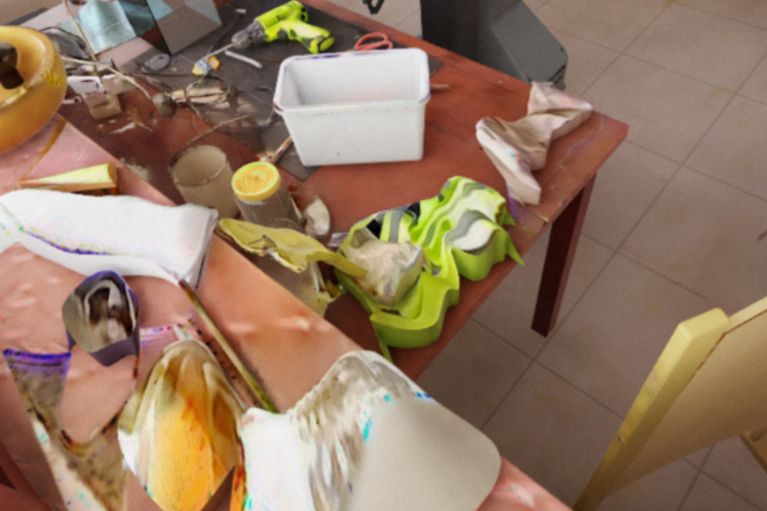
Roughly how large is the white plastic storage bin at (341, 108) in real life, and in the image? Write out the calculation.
True size ≈ 23.8 cm
Edge pixels: (275, 111), (425, 103)
Apparent size = √((425 − 275)² + (111 − 103)²) = 150 px
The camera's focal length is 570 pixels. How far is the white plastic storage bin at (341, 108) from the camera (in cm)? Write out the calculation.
Depth = focal length × true size ÷ apparent size = 570 × 23.8 ÷ 150 = 90.4 cm
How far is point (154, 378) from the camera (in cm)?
52.6
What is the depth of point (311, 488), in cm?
45.1
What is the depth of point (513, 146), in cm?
92.0
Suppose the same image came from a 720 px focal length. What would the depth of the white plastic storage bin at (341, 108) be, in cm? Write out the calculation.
Depth = focal length × true size ÷ apparent size = 720 × 23.8 ÷ 150 = 114.2 cm
